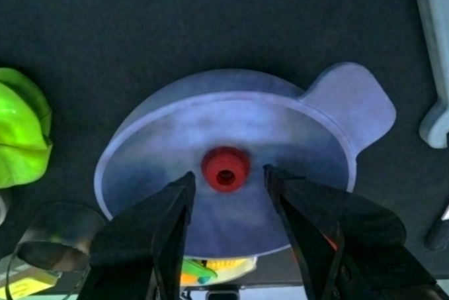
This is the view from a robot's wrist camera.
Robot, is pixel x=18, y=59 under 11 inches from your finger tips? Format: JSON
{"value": true}
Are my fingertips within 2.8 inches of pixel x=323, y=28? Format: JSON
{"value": false}
